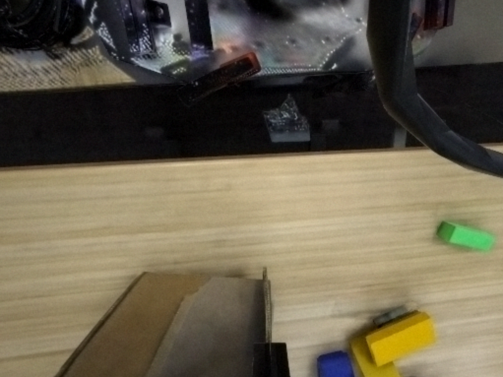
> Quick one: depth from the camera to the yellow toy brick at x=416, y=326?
10.1 inches
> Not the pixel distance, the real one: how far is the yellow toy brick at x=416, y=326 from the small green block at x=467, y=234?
3.9 inches
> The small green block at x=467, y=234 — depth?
9.9 inches
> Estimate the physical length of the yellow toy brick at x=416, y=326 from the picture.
2.6 inches
